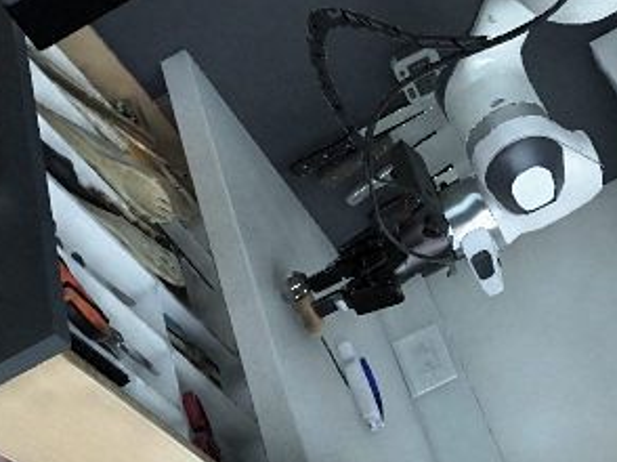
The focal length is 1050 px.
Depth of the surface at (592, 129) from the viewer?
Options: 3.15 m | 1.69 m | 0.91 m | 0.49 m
1.69 m
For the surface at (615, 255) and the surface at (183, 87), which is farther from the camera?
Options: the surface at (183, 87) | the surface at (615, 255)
the surface at (615, 255)
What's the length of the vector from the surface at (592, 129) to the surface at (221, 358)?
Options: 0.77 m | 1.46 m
0.77 m
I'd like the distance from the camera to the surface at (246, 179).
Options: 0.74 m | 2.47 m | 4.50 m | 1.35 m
1.35 m
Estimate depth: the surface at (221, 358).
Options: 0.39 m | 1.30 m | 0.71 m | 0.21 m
1.30 m
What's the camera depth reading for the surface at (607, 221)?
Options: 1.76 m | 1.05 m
1.76 m
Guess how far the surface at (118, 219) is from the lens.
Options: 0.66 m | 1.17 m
1.17 m
